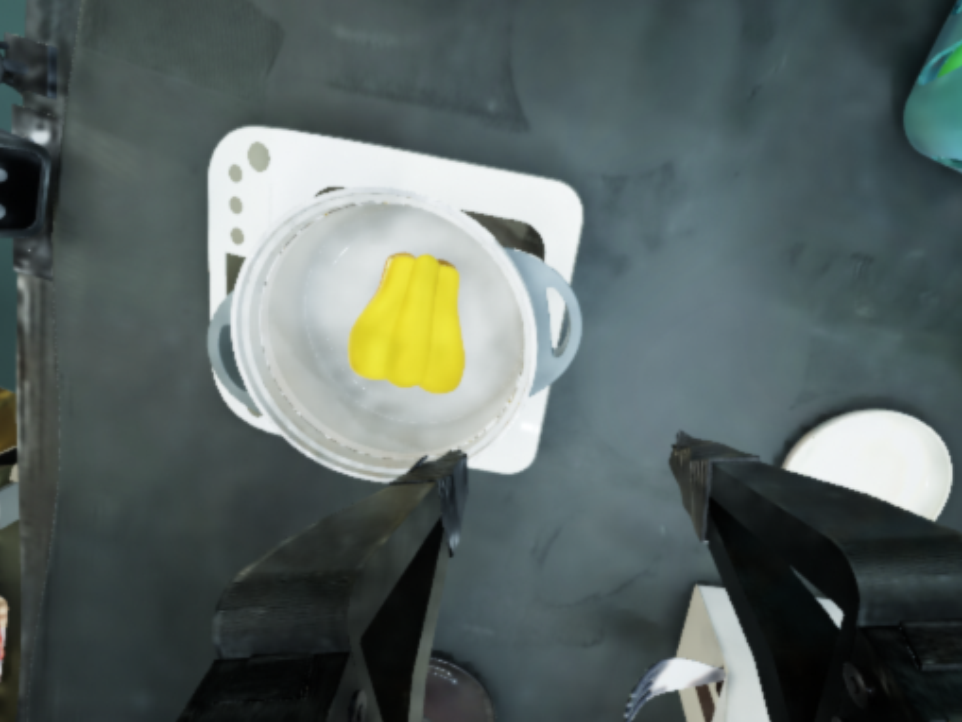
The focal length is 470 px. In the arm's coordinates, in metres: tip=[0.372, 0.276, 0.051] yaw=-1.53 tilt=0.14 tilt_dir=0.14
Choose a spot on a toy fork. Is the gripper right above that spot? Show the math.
Toy fork: at (654, 675)
Where the gripper would land: (555, 342)
Error right in the picture ≈ 0.042 m
Error up in the picture ≈ -0.158 m
Picture right, in the arm's axes = (cos(yaw), sin(yaw)) = (cos(-1.53), sin(-1.53)) = (0.041, -0.999)
Picture up, in the arm's axes = (-sin(yaw), cos(yaw)) = (0.999, 0.041)
Move = error right × picture right + error up × picture up = 0.042 × (0.041, -0.999) + (-0.158) × (0.999, 0.041) = (-0.156, -0.048) m
Goal = tip + move = (0.372, 0.276) + (-0.156, -0.048) = (0.216, 0.228) m
Distance to move = √((-0.156)² + (-0.048)²) = 0.163 m
Lined up (within 0.02 m)? 0.163 ≥ 0.02, so no
